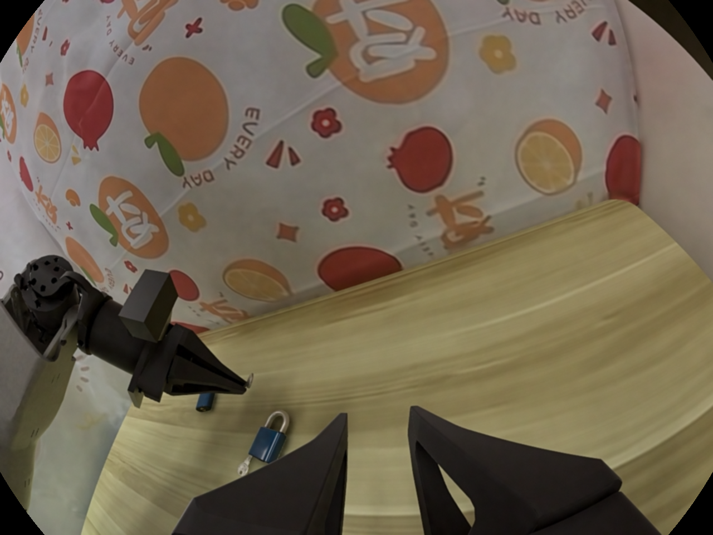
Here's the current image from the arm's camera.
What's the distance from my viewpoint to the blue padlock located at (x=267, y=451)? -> 214 mm
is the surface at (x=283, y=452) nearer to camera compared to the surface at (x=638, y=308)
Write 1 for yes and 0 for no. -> 0
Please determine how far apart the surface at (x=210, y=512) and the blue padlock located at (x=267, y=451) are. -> 240 mm
